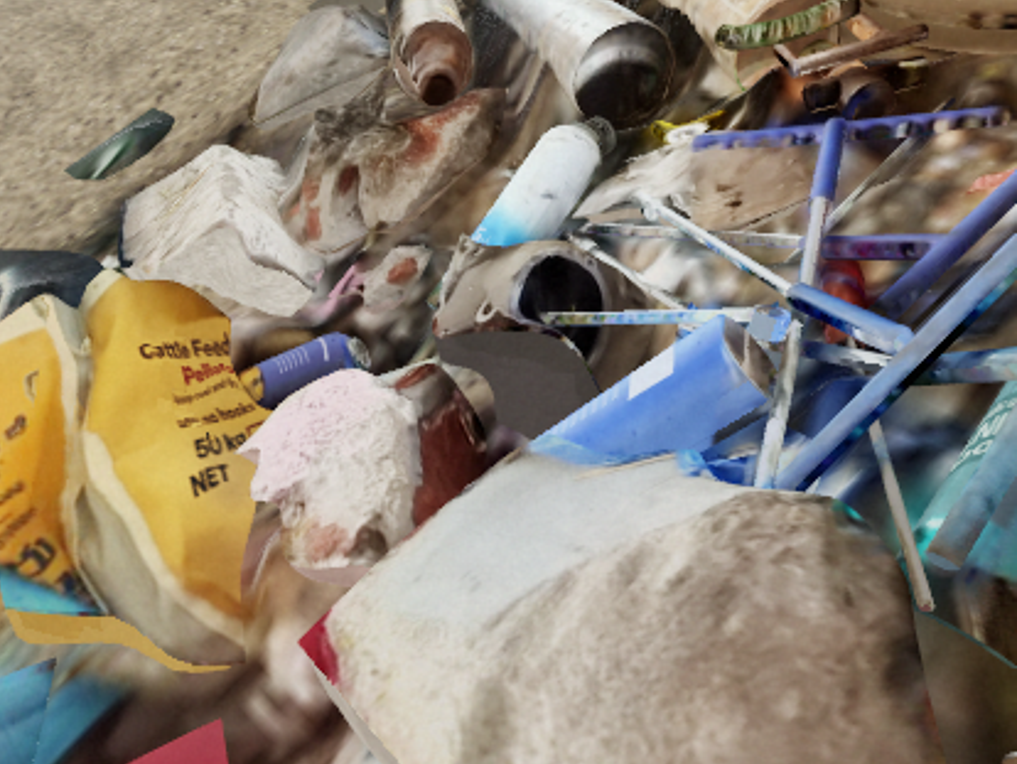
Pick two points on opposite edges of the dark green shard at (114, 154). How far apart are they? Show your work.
Actual span ≈ 14.5 cm
Endpoints: (80, 179), (171, 115)
Span in the image = √((171 - 80)² + (179 - 115)²) = 111 px
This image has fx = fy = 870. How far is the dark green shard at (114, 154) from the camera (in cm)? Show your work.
Distance from the camera = focal length · actual span / span in the image = 870 · 14.5 / 111 = 113.6 cm
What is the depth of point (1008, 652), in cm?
33.8
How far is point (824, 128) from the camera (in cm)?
60.8
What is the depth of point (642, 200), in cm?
67.5
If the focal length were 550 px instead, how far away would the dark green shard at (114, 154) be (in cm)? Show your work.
Distance from the camera = focal length · actual span / span in the image = 550 · 14.5 / 111 = 71.8 cm
